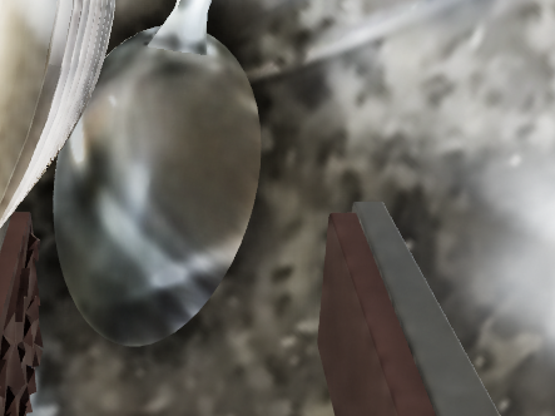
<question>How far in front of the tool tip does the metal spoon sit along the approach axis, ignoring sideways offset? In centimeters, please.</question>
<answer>approx. 2.1 cm</answer>
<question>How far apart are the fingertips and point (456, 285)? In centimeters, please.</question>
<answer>approx. 4.6 cm</answer>
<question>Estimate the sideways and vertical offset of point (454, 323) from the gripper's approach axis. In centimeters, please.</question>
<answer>right by 4.0 cm, then down by 1.8 cm</answer>
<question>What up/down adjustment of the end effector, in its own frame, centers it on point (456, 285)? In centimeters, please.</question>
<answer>down by 1.3 cm</answer>
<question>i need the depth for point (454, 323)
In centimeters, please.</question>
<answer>approx. 13.6 cm</answer>
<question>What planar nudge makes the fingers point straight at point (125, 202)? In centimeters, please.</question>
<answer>left by 0.8 cm, then up by 0.0 cm</answer>
